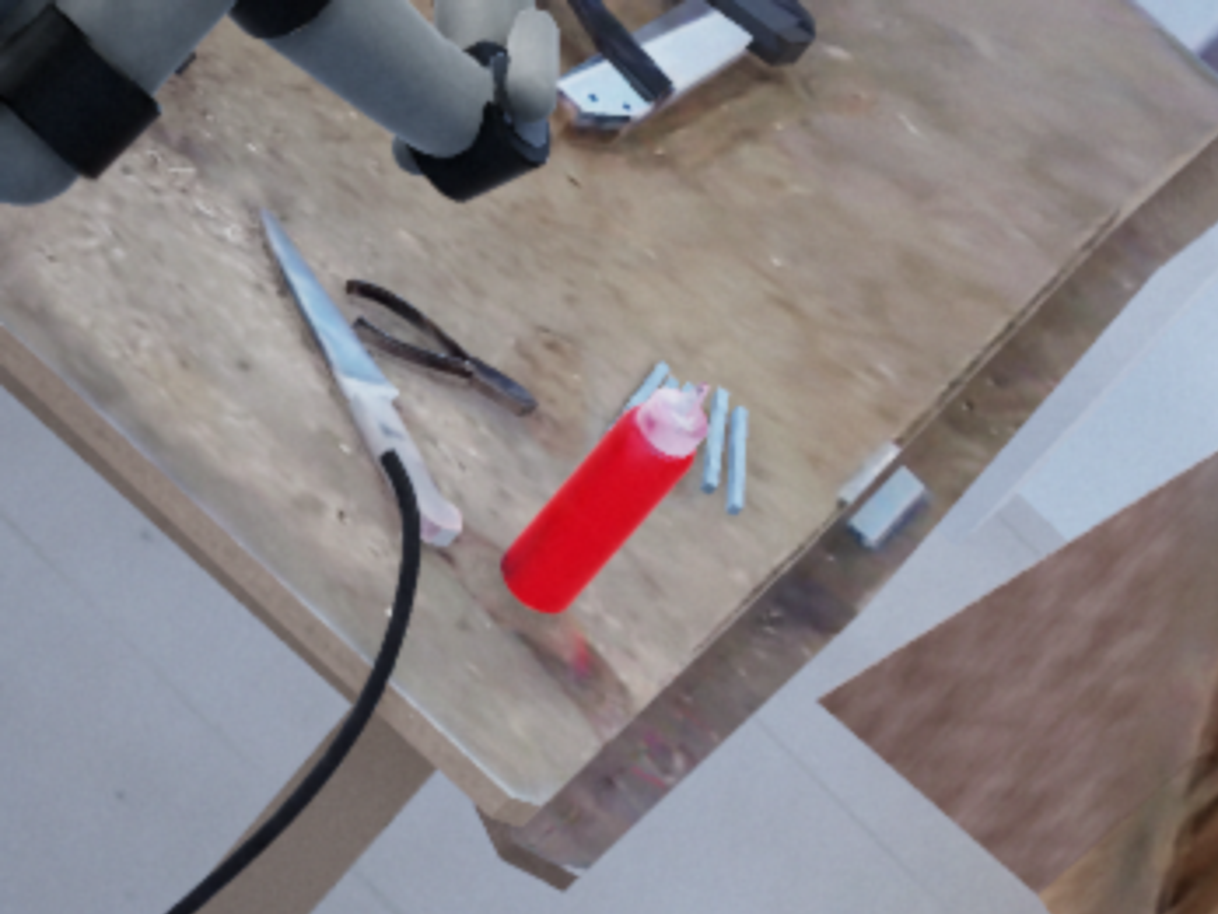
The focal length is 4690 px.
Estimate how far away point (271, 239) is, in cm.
325.1
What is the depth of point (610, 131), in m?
3.58
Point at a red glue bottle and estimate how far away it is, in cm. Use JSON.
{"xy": [600, 513], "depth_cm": 310.9}
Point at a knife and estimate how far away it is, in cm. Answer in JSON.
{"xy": [362, 379], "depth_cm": 320.8}
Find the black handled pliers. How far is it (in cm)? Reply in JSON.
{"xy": [484, 376], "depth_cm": 328.8}
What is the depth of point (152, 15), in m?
2.74
